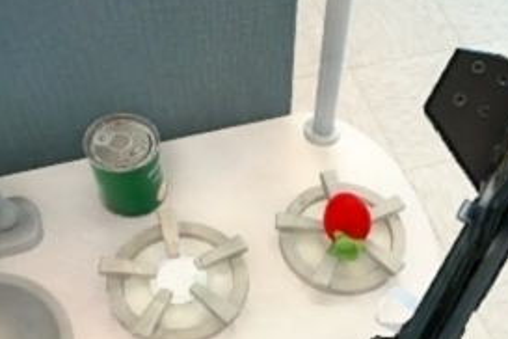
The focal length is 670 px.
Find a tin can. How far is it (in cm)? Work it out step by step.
Position in the image: (129, 144)
Edge pixels: (111, 115), (145, 215)
Apparent size = √((145 - 111)² + (215 - 115)²) = 106 px
Real size ≈ 10.1 cm
Depth = focal length × real size / apparent size = 670 × 10.1 / 106 = 63.8 cm
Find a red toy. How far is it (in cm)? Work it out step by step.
Position in the image: (343, 216)
Edge pixels: (347, 191), (347, 260)
Apparent size = 260 - 191 = 69 px
Real size ≈ 6.7 cm
Depth = focal length × real size / apparent size = 670 × 6.7 / 69 = 65.1 cm
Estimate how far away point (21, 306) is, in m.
0.638
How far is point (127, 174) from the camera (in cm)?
61.2
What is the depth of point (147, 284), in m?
0.634
